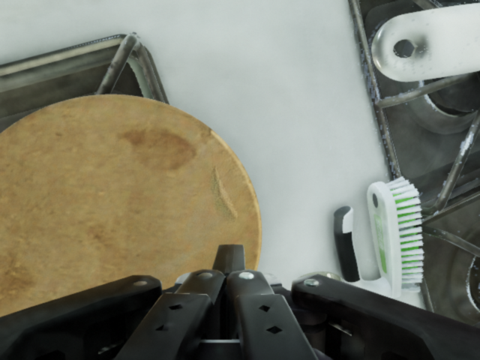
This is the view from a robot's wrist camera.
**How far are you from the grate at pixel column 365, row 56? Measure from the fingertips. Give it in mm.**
230 millimetres.

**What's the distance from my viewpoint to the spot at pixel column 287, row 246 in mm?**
301 millimetres.

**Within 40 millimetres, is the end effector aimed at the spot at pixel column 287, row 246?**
No.

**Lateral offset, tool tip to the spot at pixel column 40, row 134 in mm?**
Left by 107 millimetres.

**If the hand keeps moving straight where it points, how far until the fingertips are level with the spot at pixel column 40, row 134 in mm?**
49 millimetres.

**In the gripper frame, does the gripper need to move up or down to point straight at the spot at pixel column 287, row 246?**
Down.

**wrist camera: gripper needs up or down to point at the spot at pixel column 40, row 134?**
Up.

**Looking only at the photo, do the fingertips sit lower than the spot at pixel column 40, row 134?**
Yes.

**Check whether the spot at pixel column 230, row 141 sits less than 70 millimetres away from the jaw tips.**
No.

